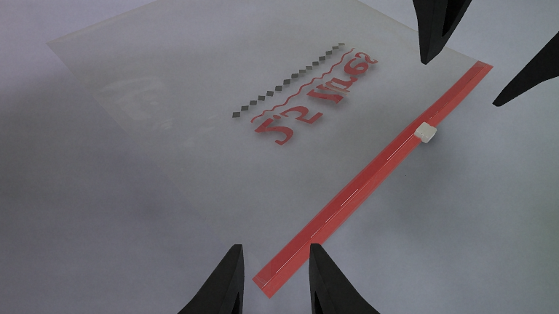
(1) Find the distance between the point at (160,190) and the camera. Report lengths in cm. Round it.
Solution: 19 centimeters, roughly.
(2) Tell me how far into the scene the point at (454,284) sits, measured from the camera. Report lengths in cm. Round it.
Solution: 17 centimeters or so.
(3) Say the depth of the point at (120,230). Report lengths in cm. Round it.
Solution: Looks like 17 centimeters.
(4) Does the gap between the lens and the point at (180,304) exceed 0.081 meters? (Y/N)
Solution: Y.
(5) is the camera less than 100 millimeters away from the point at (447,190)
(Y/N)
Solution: N.
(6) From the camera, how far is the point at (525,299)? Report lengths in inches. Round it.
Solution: That's 6 inches.
